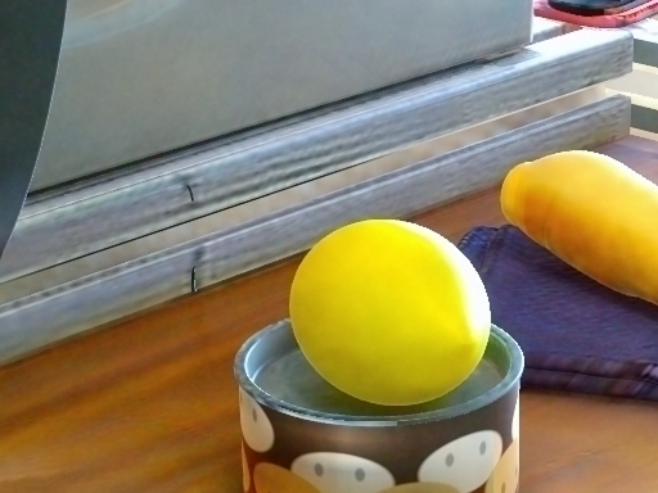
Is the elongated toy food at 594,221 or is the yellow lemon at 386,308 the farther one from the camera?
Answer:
The elongated toy food.
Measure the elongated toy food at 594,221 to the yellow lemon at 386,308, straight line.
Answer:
Roughly 13 cm.
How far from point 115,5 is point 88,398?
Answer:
Roughly 11 cm.
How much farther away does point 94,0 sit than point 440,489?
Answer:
Roughly 12 cm.
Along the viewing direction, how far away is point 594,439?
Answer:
Roughly 49 cm.
